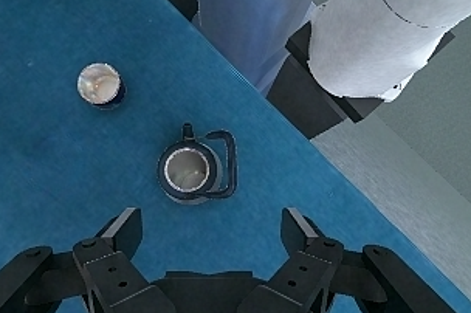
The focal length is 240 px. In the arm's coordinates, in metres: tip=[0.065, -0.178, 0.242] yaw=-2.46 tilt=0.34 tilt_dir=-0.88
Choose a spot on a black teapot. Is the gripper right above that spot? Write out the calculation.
Black teapot: at (199, 180)
Where the gripper would land: (214, 203)
Offset right in the picture ~ -0.024 m
Offset up in the picture ~ 0.035 m
Picture right, in the arm's axes = (cos(yaw), sin(yaw)) = (cos(-2.46), sin(-2.46)) = (-0.777, -0.630)
Picture up, in the arm's axes = (-sin(yaw), cos(yaw)) = (0.630, -0.777)
Move = offset right * picture right + offset up * picture up = -0.024 * (-0.777, -0.630) + 0.035 * (0.630, -0.777) = (0.041, -0.012) m
Goal = tip + move = (0.065, -0.178) + (0.041, -0.012) = (0.106, -0.190) m
Length of the move = sqrt(0.041**2 + (-0.012)**2) = 0.043 m
Lined up (within 0.02 m)? 0.043 >= 0.02, so no
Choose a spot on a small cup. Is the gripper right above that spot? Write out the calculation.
Small cup: at (96, 89)
Where the gripper would land: (214, 203)
Offset right in the picture ~ -0.186 m
Offset up in the picture ~ 0.178 m
Picture right, in the arm's axes = (cos(yaw), sin(yaw)) = (cos(-2.46), sin(-2.46)) = (-0.777, -0.630)
Picture up, in the arm's axes = (-sin(yaw), cos(yaw)) = (0.630, -0.777)
Move = offset right * picture right + offset up * picture up = -0.186 * (-0.777, -0.630) + 0.178 * (0.630, -0.777) = (0.257, -0.021) m
Goal = tip + move = (0.065, -0.178) + (0.257, -0.021) = (0.322, -0.199) m
Length of the move = sqrt(0.257**2 + (-0.021)**2) = 0.258 m
Lined up (within 0.02 m)? 0.258 >= 0.02, so no
